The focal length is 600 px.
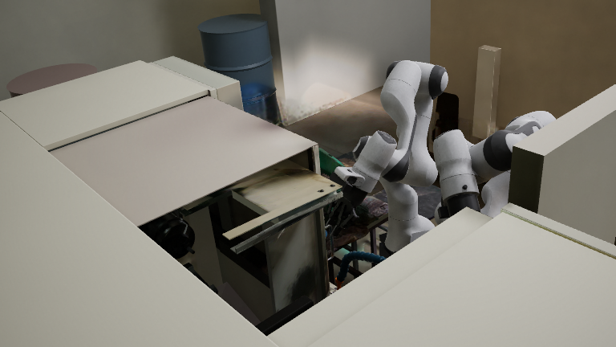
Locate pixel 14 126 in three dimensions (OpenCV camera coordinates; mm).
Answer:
(-936, -149, 1917)

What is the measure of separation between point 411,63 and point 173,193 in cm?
93.8

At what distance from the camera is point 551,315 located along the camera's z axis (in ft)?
3.268

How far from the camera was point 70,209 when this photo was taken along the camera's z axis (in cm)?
143.0

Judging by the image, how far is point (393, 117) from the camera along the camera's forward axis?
1989 millimetres

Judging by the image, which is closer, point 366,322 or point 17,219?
point 366,322

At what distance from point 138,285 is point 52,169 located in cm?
63.3

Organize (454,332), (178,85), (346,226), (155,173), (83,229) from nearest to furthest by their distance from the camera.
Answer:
1. (454,332)
2. (83,229)
3. (155,173)
4. (346,226)
5. (178,85)

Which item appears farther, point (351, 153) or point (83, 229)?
point (351, 153)

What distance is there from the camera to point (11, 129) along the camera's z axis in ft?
6.219

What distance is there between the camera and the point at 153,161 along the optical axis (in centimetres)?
166.7

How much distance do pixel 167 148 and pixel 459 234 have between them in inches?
35.10

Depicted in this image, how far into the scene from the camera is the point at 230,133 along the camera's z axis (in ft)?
5.870

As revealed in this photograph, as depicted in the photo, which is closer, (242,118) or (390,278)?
(390,278)

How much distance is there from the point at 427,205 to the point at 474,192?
1364 millimetres

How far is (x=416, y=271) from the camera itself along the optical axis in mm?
1122

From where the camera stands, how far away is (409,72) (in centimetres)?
198.1

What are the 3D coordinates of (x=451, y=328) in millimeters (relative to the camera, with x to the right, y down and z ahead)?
(236, 254, 989)

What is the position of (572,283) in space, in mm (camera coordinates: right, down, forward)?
(465, 193, 1061)

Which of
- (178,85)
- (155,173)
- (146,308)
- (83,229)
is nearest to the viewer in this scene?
(146,308)

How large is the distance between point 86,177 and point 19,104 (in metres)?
0.680

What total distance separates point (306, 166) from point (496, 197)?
1.916ft

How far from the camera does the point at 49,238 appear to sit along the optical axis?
1327mm
